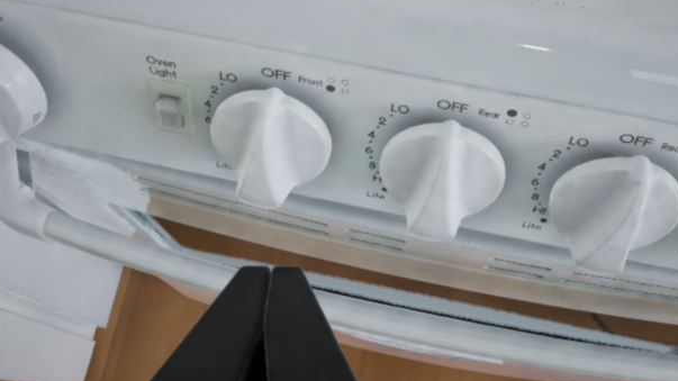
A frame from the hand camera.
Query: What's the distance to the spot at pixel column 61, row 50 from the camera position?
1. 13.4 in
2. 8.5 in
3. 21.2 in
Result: 1
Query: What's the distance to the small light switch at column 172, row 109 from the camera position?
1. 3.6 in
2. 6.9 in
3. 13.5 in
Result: 3
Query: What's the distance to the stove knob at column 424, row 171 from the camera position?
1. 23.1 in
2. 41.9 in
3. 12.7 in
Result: 3
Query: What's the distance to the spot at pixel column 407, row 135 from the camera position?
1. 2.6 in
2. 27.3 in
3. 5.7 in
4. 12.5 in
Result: 4
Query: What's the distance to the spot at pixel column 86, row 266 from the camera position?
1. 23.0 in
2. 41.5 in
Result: 2
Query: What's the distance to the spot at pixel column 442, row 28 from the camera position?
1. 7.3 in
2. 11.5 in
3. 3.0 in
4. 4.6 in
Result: 2
